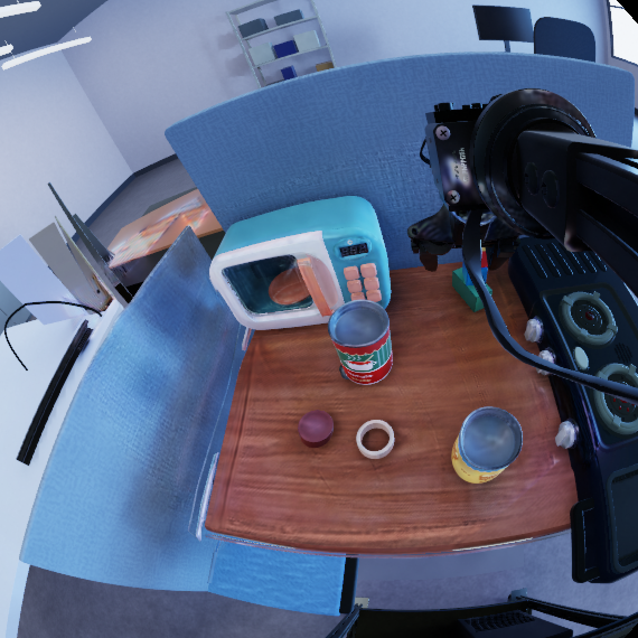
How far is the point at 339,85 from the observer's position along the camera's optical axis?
1.003ft

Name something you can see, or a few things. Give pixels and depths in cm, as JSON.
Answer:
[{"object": "tomato sauce can", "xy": [365, 349], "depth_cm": 33.8}, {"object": "yellow pineapple can", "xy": [482, 440], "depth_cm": 26.7}, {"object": "teal toy microwave", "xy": [326, 235], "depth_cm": 35.3}, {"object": "round block", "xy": [320, 423], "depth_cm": 35.6}]

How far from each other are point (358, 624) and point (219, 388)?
0.666m

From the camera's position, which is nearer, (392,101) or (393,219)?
(392,101)

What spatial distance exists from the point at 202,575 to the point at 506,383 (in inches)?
23.73

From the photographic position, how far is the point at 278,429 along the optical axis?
0.379 meters

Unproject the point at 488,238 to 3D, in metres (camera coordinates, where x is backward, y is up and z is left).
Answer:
(-0.233, 0.064, -0.139)

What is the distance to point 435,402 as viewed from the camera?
35.3 centimetres

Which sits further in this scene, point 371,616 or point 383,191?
point 371,616

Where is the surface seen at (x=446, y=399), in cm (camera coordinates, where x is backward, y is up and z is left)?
(-35.2, -9.2, -15.0)

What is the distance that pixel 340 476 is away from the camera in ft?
1.062

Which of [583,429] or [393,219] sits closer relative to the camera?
[583,429]

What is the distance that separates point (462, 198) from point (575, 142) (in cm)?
5.4

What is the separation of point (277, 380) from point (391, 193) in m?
0.298

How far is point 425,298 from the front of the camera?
17.99 inches

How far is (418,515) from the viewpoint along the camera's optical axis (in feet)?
0.905

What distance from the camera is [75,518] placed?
28.2 centimetres

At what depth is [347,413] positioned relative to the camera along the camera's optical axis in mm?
372
